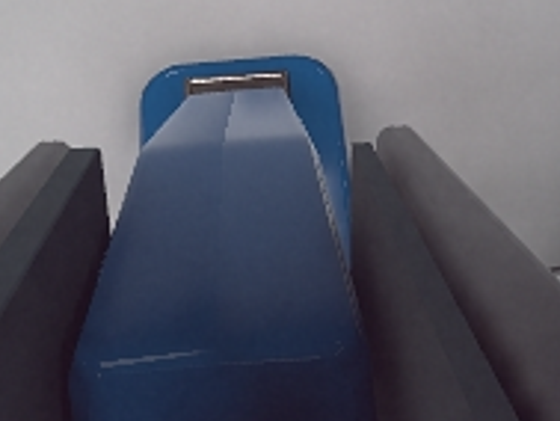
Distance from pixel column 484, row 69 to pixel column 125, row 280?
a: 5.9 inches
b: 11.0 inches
a
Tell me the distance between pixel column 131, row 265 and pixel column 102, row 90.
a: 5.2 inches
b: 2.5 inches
a
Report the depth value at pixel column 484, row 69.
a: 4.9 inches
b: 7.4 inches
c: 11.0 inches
b
